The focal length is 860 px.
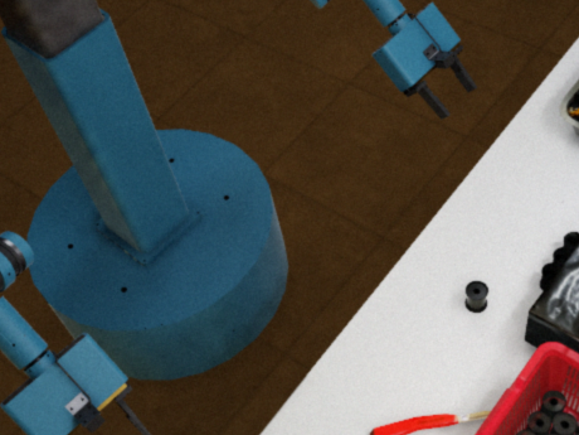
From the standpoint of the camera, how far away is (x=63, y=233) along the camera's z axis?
1949 millimetres

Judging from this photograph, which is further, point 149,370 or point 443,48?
point 149,370

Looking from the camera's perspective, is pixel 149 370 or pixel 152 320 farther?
pixel 149 370

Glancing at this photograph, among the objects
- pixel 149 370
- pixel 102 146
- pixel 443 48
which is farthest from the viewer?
pixel 149 370

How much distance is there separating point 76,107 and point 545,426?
958 mm

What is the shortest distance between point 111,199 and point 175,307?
0.254m

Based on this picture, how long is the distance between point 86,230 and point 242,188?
36.0 cm

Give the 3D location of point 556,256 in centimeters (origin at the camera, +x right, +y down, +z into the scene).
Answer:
(36.8, 5.3, 116.1)

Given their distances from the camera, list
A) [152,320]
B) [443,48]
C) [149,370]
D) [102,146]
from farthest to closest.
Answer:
[149,370] > [152,320] > [102,146] > [443,48]

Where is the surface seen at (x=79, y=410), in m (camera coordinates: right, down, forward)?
(-0.277, 0.255, 1.135)

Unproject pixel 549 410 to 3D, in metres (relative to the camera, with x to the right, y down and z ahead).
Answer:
(0.317, 0.235, 1.022)

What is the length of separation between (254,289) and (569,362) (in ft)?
3.129

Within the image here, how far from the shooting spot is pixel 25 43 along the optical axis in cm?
147.0

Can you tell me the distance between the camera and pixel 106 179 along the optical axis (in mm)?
1673

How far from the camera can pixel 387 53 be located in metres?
1.463

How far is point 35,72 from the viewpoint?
1.510 metres

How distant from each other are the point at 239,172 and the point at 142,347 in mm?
456

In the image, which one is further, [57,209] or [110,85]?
[57,209]

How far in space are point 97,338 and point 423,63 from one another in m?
0.894

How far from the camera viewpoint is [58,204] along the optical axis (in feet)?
6.574

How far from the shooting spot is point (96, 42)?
4.872 feet

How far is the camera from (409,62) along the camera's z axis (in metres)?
1.473

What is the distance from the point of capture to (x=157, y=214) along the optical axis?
1828mm
